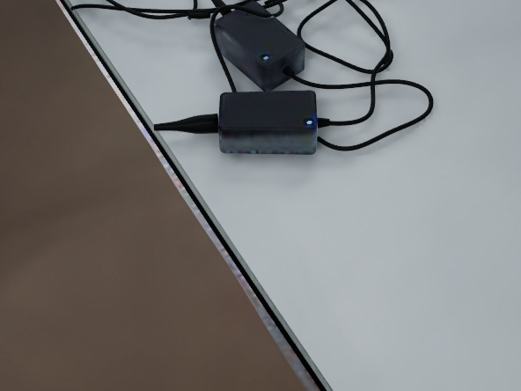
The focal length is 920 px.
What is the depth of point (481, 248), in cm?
68.2
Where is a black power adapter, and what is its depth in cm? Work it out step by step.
Location: (272, 43)
Opposite edges: (238, 69), (279, 21)
Apparent size = sqrt((279 - 238)**2 + (69 - 21)**2) = 63 px
Real size ~ 5.6 cm
Distance = focal length * real size / apparent size = 920 * 5.6 / 63 = 81.8 cm
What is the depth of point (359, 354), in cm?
63.2
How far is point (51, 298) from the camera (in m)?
0.682
